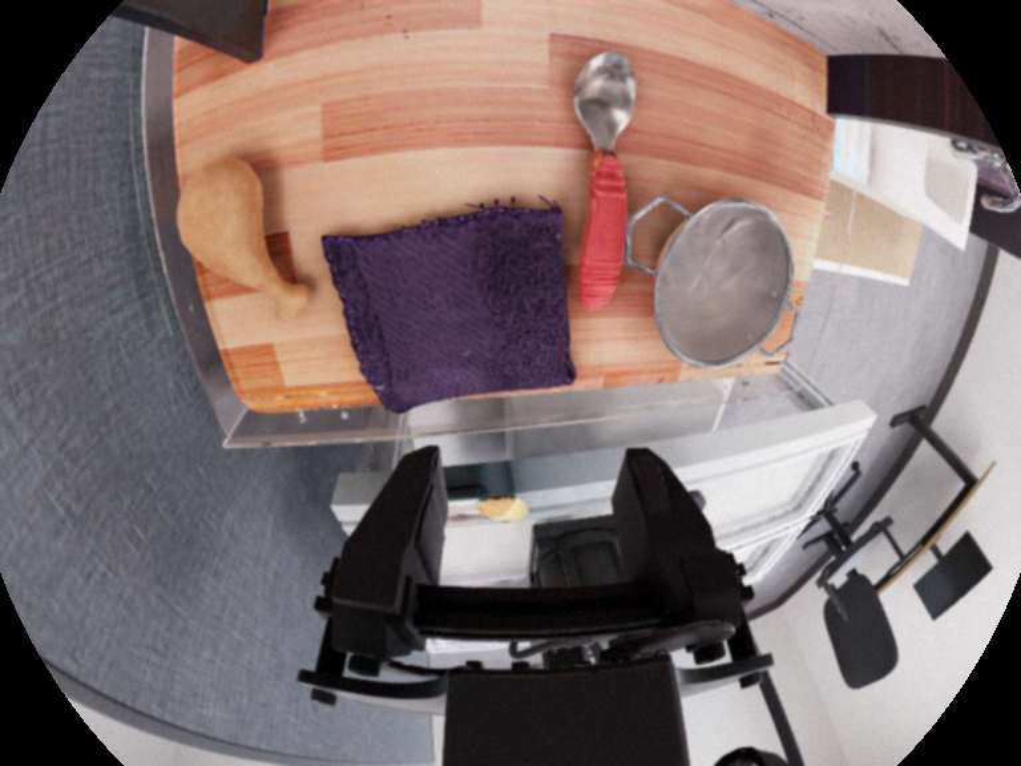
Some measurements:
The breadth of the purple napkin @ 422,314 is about 111 millimetres.
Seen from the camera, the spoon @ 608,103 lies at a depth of 137 millimetres.
